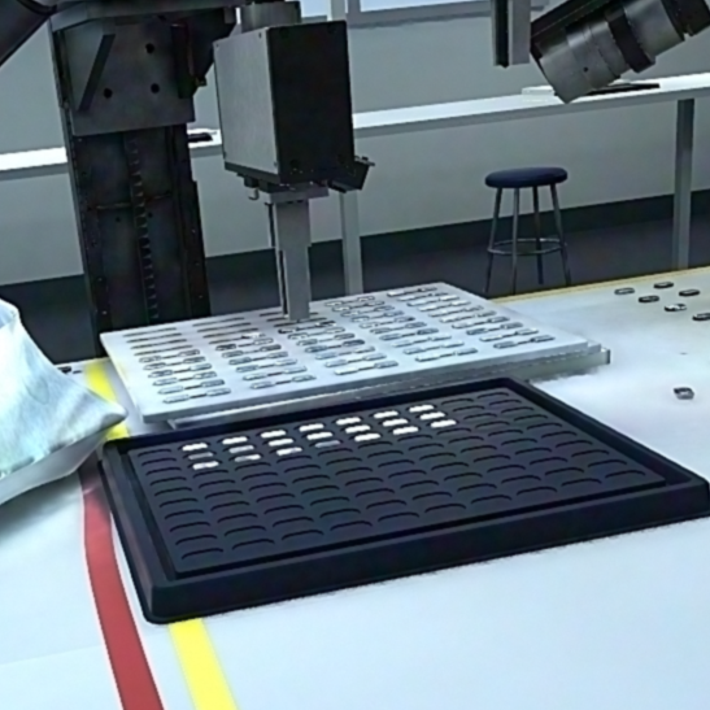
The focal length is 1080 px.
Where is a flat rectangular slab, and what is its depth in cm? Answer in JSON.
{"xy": [173, 382], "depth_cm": 68.1}
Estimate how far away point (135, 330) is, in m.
0.830
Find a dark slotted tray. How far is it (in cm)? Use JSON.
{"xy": [541, 475], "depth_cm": 50.7}
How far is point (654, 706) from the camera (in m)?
0.347
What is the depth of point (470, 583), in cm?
43.8
